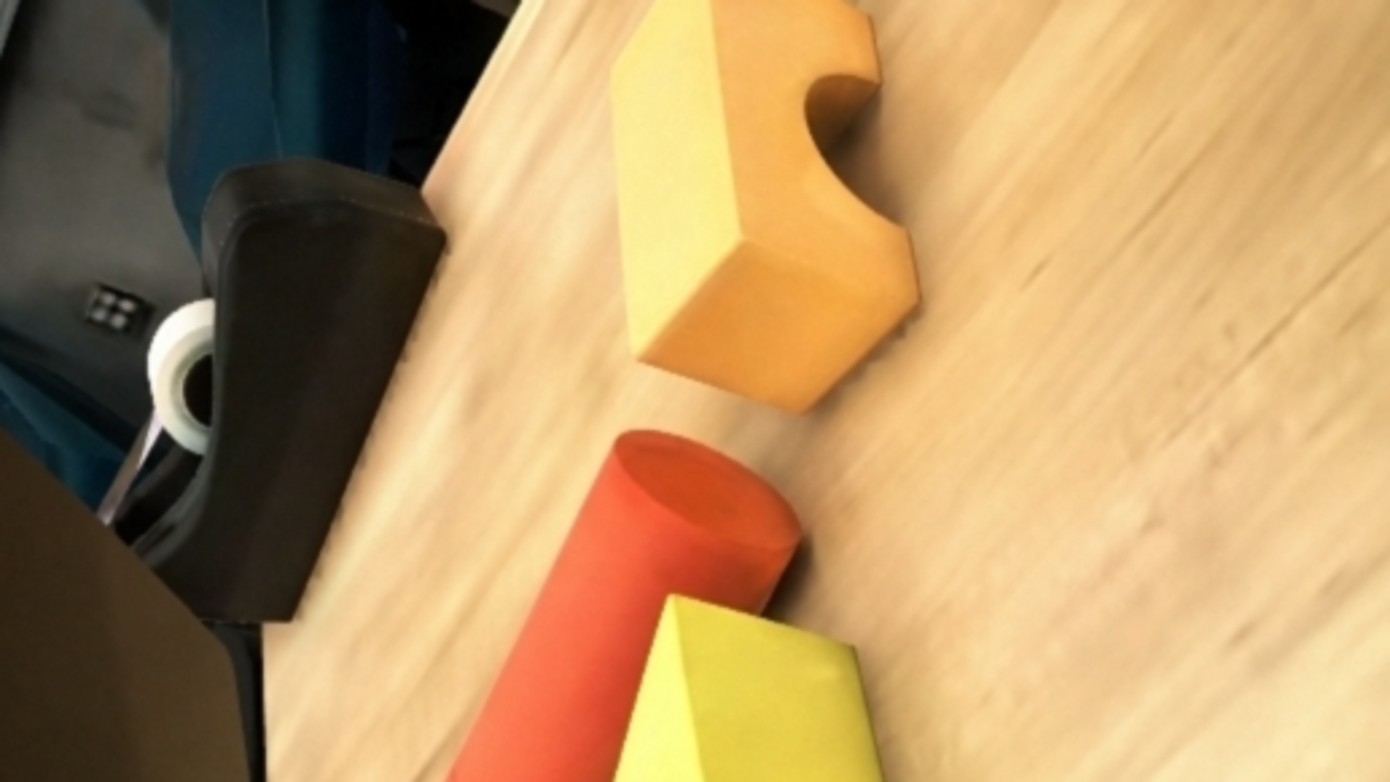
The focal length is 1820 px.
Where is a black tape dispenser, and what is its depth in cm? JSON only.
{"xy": [251, 533], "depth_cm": 57.2}
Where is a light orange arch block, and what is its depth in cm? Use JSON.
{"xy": [746, 87], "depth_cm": 32.7}
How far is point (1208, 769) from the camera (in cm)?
24.6
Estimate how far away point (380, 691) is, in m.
0.519
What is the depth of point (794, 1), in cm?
34.9
